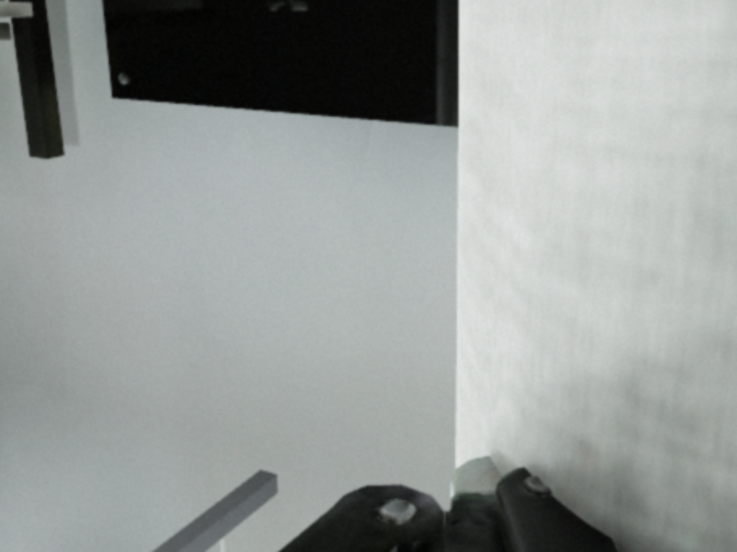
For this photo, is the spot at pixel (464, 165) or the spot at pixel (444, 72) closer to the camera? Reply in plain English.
The spot at pixel (464, 165), I think.
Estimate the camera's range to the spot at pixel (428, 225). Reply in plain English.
Maybe 5.0 feet.
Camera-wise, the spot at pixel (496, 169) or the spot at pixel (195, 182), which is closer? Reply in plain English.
Should be the spot at pixel (496, 169).
